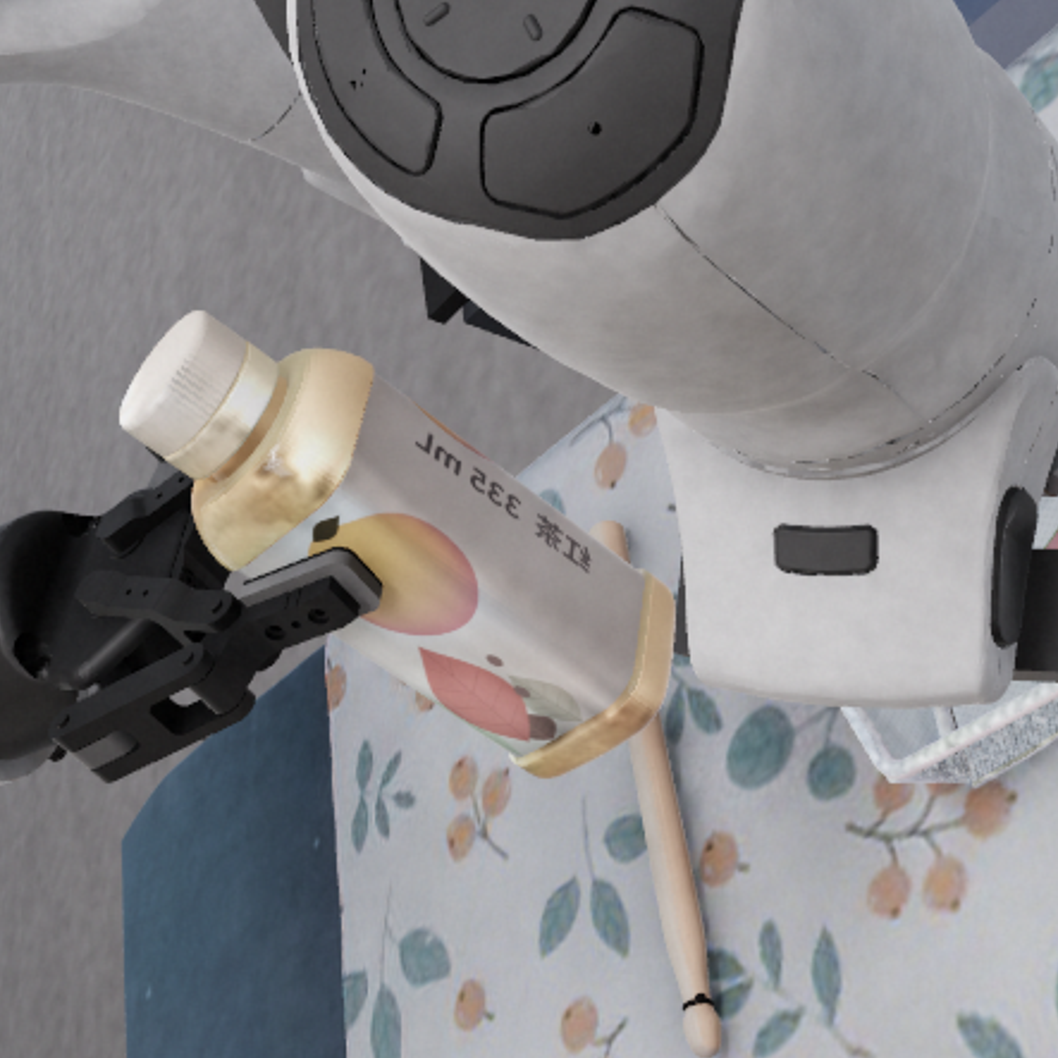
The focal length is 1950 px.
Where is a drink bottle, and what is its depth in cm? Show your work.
Pixel: (497, 605)
Endpoints: (217, 406), (649, 721)
Size in the image = sqrt((649 - 217)^2 + (721 - 406)^2) = 535 px
True size ≈ 16.0 cm
Depth = focal length * true size / size in the image = 1950 * 16.0 / 535 = 58.3 cm
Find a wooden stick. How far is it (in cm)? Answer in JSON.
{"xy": [674, 911], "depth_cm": 74.0}
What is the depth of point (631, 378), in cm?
31.7
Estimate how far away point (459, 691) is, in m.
0.591
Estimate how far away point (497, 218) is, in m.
0.274
